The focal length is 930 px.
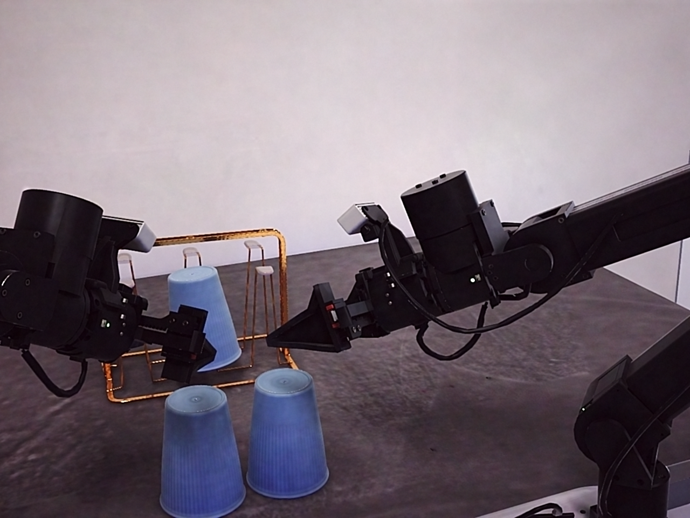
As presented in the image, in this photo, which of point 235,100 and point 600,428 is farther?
point 235,100

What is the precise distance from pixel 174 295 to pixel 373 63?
2.110 ft

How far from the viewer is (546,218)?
775 mm

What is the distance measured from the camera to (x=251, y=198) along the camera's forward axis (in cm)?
153.4

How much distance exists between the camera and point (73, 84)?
4.503 ft

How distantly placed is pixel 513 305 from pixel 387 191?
0.363 meters

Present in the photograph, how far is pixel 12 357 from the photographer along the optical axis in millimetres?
1229

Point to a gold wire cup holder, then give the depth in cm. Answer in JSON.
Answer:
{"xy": [177, 240], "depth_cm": 112.8}

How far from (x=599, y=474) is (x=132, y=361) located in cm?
63.3

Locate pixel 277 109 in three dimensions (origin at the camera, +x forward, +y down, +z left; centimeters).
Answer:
(150.8, -24.1, 10.8)

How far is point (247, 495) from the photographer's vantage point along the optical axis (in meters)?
0.927

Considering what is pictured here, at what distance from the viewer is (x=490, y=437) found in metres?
1.023

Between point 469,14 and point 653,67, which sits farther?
point 653,67

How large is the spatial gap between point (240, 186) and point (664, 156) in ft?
2.867

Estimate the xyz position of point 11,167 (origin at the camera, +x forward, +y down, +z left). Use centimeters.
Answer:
(137.1, -13.5, 49.0)

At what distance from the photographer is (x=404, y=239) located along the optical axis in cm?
84.2

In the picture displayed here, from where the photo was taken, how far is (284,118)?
1517 mm
